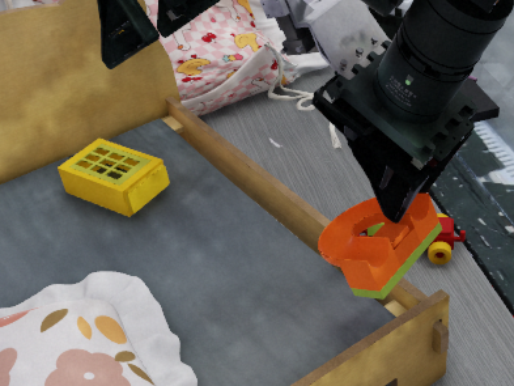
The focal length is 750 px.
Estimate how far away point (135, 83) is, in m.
0.901
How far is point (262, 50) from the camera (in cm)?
106.7
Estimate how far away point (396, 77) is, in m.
0.506
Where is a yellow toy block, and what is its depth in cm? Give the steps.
Pixel: (144, 175)
Edges: (69, 158), (159, 193)
Size in pixels = sqrt((159 - 69)**2 + (193 - 158)**2) = 97 px
Physical size ~ 10.7 cm
Depth = focal length * physical size / size in pixels = 750 * 10.7 / 97 = 82.7 cm
